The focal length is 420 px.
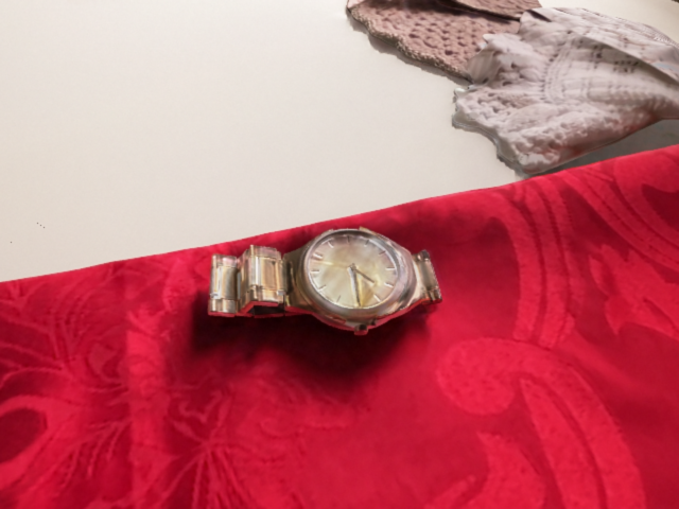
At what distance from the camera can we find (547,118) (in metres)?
0.26

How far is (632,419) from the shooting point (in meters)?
0.14

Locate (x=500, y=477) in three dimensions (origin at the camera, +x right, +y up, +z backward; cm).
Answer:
(4.7, -6.6, -12.3)

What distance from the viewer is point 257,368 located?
139 millimetres

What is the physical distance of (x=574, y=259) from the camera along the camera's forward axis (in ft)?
0.60

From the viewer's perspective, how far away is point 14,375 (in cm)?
12.6

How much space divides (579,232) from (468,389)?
0.323 ft

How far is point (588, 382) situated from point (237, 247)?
13.9 cm

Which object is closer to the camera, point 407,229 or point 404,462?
point 404,462

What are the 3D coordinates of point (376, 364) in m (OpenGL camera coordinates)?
(0.013, -0.038, -0.144)

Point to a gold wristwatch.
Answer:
(329, 283)

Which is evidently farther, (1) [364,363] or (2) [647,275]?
(2) [647,275]

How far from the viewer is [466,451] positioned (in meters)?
0.13

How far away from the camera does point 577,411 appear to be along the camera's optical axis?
0.458ft

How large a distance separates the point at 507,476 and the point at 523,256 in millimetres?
92

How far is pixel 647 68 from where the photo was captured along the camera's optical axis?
28.3 centimetres

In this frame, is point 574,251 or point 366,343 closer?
point 366,343

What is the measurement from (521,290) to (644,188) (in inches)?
3.82
